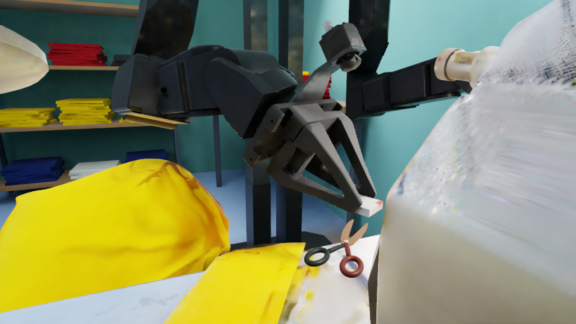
From this vantage point, how far off is the scissors near (x=352, y=274) in m? Reply in plain English.
The z-distance from the camera to the scissors near (x=352, y=274) is 0.265 meters.
Find the distance between pixel (x=287, y=172) and the camera. In m, please. Reply in plain English.
The camera sees pixel (x=287, y=172) at a depth of 0.287 meters.
What's the range from the camera to pixel (x=319, y=218) in m? Reply in plain English.
Measured from the camera, pixel (x=319, y=218) is 2.047 meters away.
Is the gap between the camera and pixel (x=475, y=281) smaller than 0.2 meters?
yes
